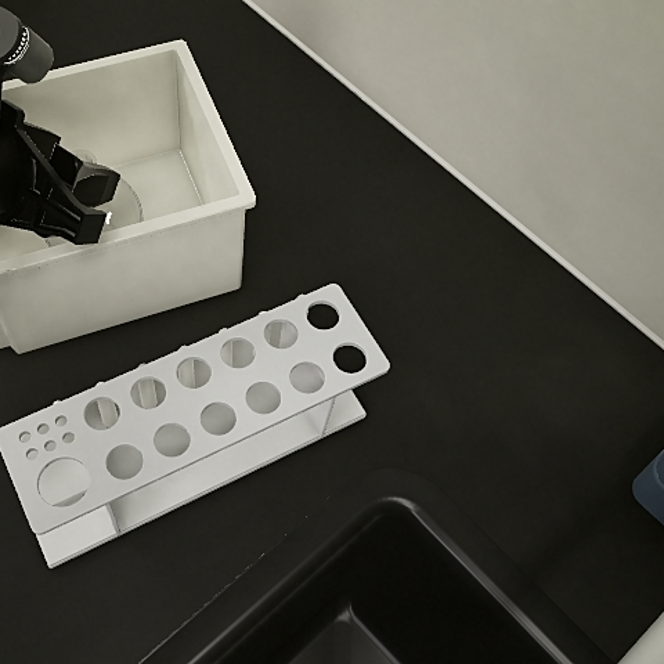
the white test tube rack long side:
9.3 inches
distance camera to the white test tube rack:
19.6 inches
